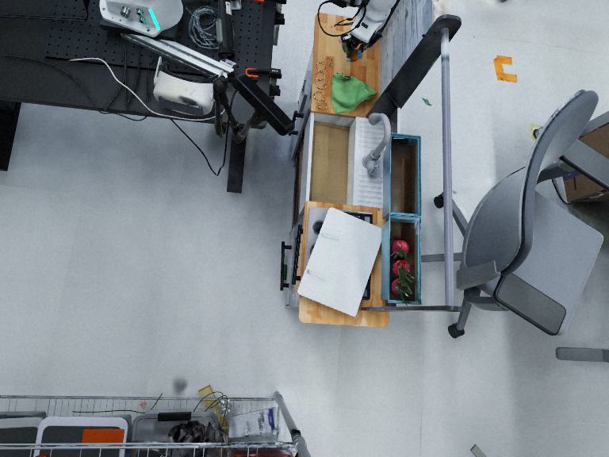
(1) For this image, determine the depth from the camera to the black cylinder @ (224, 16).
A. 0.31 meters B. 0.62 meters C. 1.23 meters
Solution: C. 1.23 meters
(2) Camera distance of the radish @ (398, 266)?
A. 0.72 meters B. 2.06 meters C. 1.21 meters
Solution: C. 1.21 meters
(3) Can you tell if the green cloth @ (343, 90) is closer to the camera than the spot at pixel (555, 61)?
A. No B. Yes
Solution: B. Yes
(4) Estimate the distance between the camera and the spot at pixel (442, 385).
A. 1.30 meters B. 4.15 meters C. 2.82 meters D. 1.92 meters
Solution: D. 1.92 meters
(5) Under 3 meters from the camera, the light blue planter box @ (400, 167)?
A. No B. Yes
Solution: B. Yes
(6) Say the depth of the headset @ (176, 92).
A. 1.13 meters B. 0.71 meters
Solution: A. 1.13 meters
